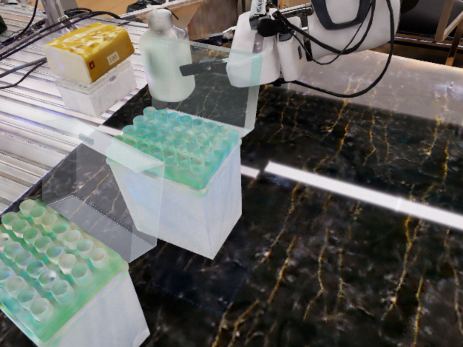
Before I do anything, I need to know how wide the mottled yellow-brown package is. Give it in cm. A rough figure will do. 15 cm, roughly.
Not the pixel distance, the real one: how far is the mottled yellow-brown package at 115,44 from the white tip box at 120,75? Give it in cm. A rough figure will do. Approximately 6 cm.
How far off is the white tip box at 120,75 from whoever took this picture? Give it in cm. A rough figure will do. Somewhere near 74 cm.
